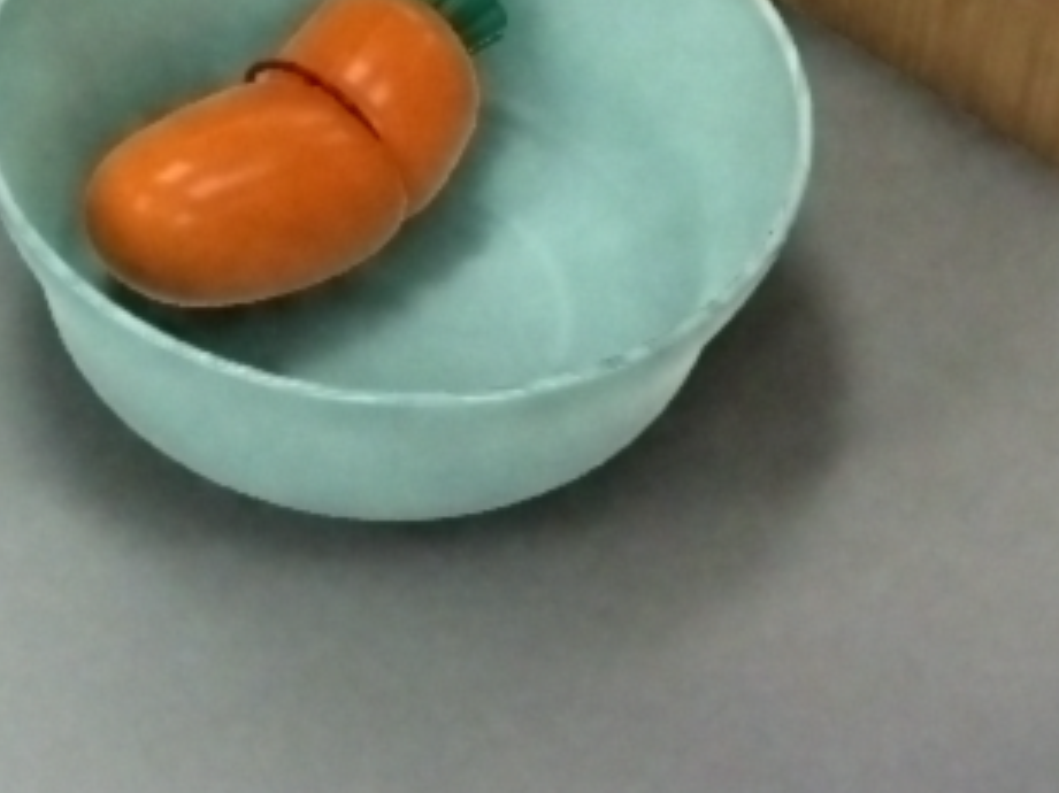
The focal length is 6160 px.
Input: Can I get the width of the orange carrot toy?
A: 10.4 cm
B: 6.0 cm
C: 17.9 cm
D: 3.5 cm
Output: D: 3.5 cm
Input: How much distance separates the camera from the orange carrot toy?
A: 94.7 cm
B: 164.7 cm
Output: A: 94.7 cm
